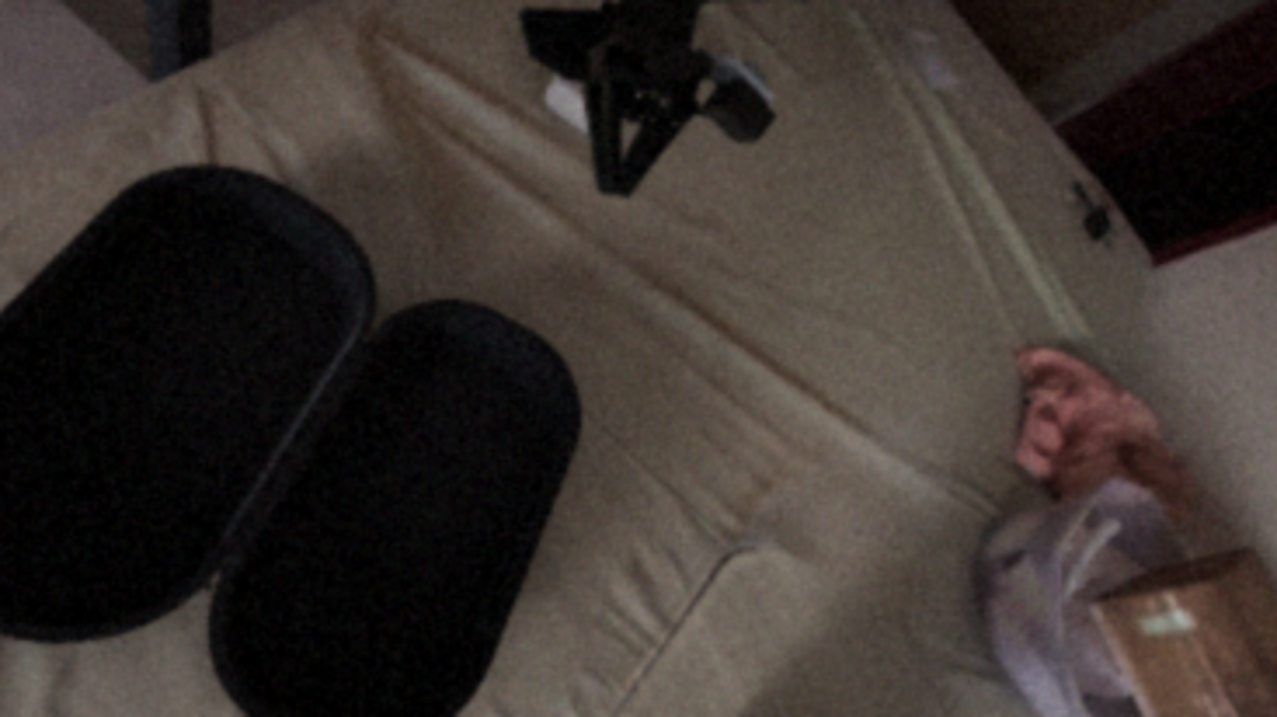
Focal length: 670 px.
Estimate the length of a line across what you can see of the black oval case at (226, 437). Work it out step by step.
Real size ≈ 27.5 cm
Edges: (156, 619), (318, 205)
Size in pixels = sqrt((318 - 156)^2 + (619 - 205)^2) = 445 px
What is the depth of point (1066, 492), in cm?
88.9
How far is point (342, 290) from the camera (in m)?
0.505
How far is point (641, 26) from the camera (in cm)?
44.9
